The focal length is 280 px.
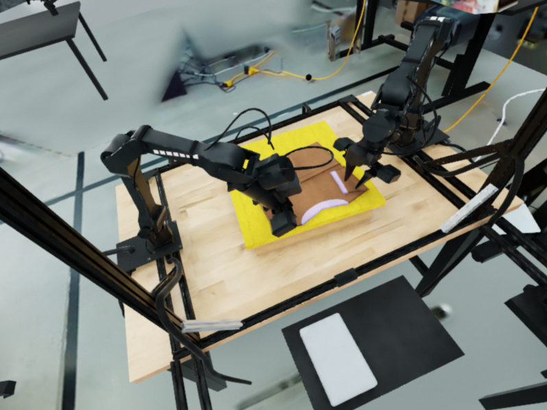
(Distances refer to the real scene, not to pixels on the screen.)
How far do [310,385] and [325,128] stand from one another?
2.706 ft

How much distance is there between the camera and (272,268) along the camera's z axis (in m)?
0.846

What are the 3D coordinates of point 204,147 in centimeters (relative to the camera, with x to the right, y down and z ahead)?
(-14.3, -11.8, 58.4)

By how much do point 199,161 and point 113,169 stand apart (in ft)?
0.651

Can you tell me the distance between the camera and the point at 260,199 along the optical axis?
25.54 inches

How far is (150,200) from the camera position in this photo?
0.763 metres

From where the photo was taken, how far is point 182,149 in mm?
568

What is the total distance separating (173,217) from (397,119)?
0.777m

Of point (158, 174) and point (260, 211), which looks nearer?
point (260, 211)

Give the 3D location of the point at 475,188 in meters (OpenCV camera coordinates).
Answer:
(0.647, -0.050, 0.941)

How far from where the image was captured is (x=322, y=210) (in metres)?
0.830

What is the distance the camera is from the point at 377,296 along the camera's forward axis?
2.530ft

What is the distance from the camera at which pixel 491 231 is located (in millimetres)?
823

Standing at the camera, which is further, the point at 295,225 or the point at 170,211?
the point at 170,211

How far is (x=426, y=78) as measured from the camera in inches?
32.49

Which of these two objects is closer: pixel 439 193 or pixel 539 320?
pixel 539 320

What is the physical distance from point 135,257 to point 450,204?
3.340 feet
